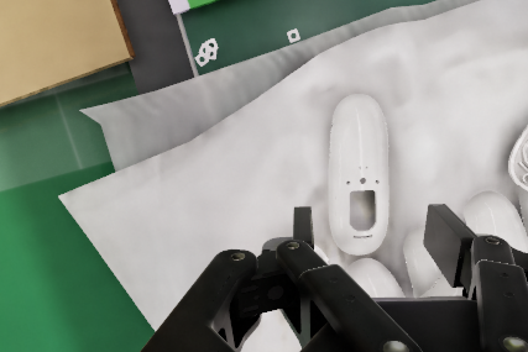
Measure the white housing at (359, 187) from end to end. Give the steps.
Real size ~ 9.7 cm
Endpoints: (359, 93), (359, 255)
Apparent size = 255 - 93 = 162 px
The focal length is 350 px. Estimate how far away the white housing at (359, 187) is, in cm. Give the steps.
Distance = focal length * real size / apparent size = 350 * 9.7 / 162 = 21.0 cm
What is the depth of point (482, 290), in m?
0.09
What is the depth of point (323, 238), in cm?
22.8
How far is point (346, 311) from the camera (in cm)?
8.5
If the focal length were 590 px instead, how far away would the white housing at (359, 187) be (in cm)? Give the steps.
Distance = focal length * real size / apparent size = 590 * 9.7 / 162 = 35.3 cm
